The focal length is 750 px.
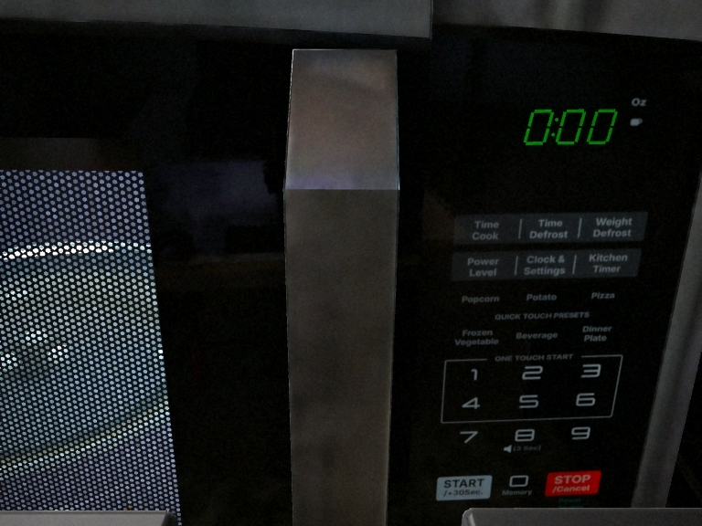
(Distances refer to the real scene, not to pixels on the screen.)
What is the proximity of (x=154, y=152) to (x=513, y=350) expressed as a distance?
0.428 feet

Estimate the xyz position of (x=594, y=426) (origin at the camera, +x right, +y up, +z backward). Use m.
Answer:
(0.085, -0.057, -0.260)

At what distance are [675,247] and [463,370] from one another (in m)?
0.077

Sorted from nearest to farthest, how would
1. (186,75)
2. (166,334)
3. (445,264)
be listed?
(186,75)
(166,334)
(445,264)

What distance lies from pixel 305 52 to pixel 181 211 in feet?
0.173

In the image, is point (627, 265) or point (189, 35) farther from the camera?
point (627, 265)

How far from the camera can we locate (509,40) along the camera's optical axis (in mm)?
204

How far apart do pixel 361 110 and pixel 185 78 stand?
0.046 metres

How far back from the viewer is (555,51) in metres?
0.206

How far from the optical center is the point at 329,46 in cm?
17.5

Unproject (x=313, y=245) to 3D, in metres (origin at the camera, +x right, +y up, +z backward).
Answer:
(-0.008, 0.004, -0.158)

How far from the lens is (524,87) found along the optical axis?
0.209 m

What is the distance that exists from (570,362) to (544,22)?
11.1 cm

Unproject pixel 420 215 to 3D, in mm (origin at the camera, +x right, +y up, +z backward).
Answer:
(18, 12, -192)

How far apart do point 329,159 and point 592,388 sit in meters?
0.145

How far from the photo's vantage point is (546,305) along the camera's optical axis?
239mm

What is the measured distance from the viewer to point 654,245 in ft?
0.763

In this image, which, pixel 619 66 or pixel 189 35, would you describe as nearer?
pixel 189 35

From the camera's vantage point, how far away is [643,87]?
0.212m

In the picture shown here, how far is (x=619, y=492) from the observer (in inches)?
10.76

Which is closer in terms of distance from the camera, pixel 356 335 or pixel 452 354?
pixel 356 335

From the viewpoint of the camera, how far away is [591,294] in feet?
0.782

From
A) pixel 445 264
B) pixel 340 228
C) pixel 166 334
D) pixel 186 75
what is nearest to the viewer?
pixel 340 228
